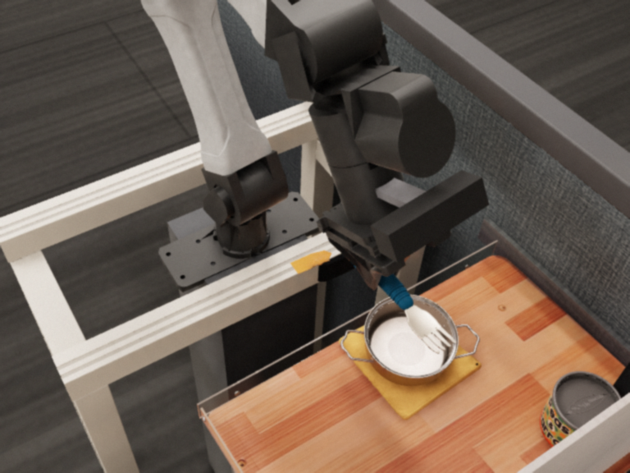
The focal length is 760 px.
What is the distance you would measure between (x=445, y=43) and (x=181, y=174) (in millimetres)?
386

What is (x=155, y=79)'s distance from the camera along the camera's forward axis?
2.29 m

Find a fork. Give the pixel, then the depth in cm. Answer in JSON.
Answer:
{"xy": [394, 286], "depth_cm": 72.1}

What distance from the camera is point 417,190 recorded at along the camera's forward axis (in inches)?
23.30

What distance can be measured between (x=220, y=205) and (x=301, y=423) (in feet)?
0.82

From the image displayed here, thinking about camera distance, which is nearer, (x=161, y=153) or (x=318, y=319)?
(x=318, y=319)

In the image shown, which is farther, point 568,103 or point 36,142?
point 568,103

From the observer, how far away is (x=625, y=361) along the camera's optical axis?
835 mm

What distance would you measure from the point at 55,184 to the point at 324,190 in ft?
3.45

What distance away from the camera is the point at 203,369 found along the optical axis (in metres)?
1.15

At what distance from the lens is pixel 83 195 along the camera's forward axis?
976mm

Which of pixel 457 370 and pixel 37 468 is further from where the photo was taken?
pixel 37 468

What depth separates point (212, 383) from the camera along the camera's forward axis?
44.50 inches

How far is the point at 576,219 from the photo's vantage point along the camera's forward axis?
81.1cm

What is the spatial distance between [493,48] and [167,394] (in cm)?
154.2

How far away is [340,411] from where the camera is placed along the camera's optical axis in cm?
78.9

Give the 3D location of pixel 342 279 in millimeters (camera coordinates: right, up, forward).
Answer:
(51, -80, 1397)

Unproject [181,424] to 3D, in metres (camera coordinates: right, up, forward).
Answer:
(-0.278, -0.393, 1.577)
